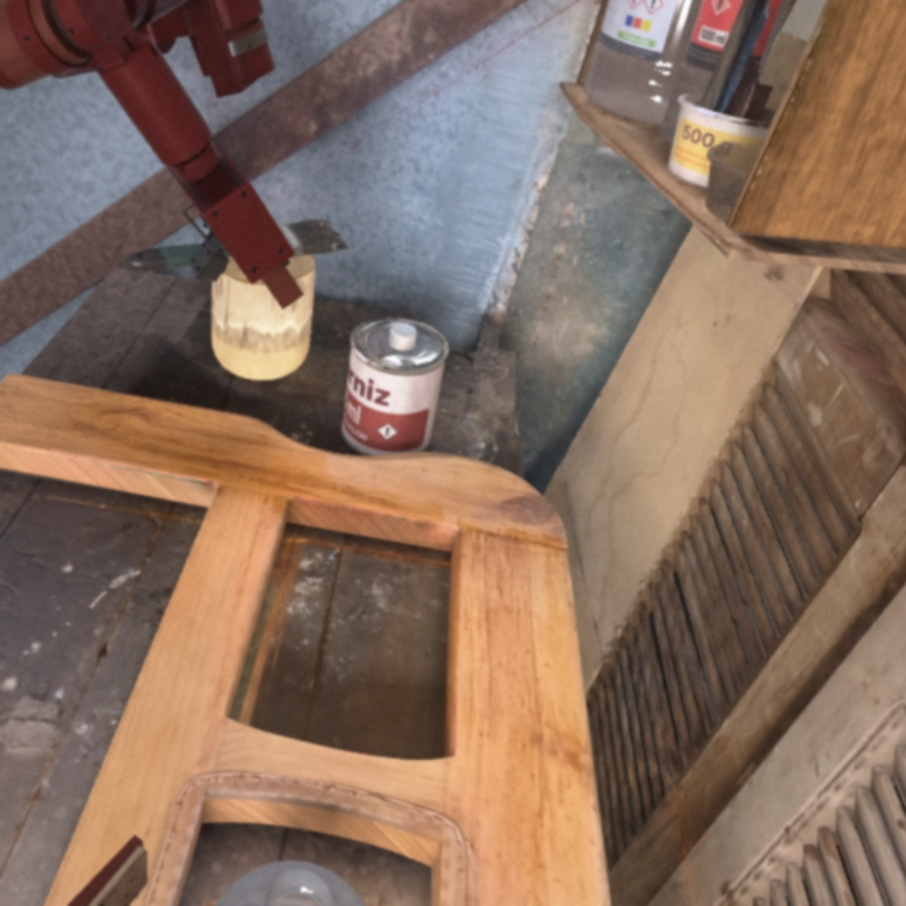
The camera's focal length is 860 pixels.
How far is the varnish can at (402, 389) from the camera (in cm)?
96.3
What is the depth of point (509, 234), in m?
1.272
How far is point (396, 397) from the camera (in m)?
0.942
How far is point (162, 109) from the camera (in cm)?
62.7
